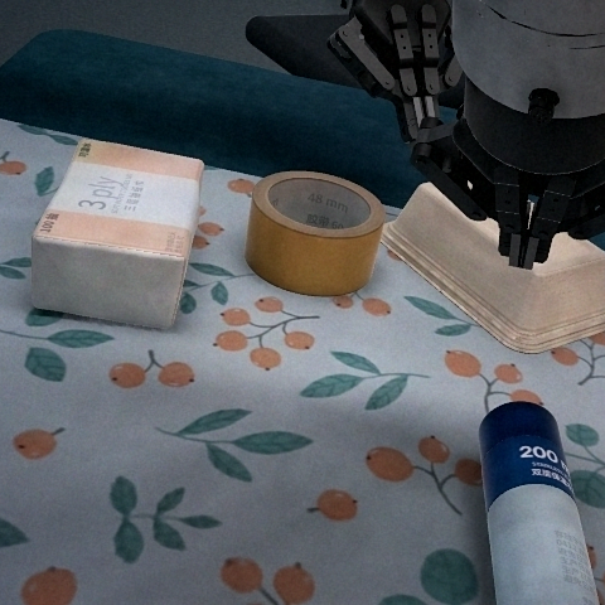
Q1. Give me the width of the tissue box seen at x=149, y=224, please. Use inches.
A1. 4

Q2. If I drew a straight line from the yellow tape roll seen at x=308, y=211 to the tissue box seen at x=149, y=224, how long would it be, in inches?
A2. 7

Q3. To grasp the yellow tape roll, what opening width is needed, in inches?
A3. 4

Q4. Is it the tissue box seen at x=149, y=224 or the yellow tape roll that's farther from the camera?
A4. yellow tape roll

